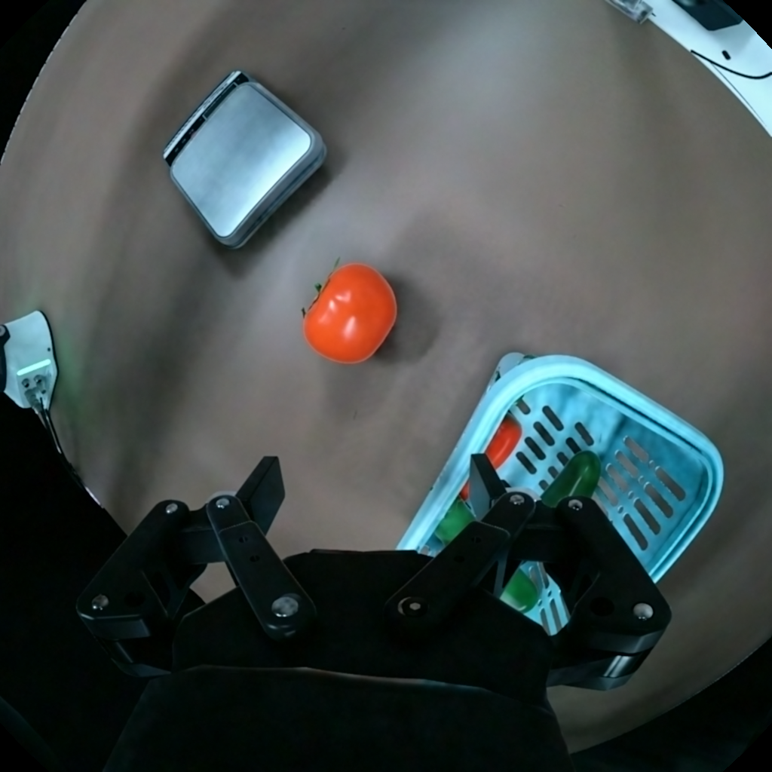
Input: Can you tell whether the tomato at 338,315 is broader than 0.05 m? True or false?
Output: true
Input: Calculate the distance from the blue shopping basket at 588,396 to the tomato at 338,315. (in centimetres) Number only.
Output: 24.8
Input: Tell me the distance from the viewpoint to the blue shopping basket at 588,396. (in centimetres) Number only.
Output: 30.8
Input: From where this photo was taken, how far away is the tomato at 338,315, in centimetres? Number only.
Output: 24.7
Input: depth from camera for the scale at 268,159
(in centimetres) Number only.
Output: 27.4
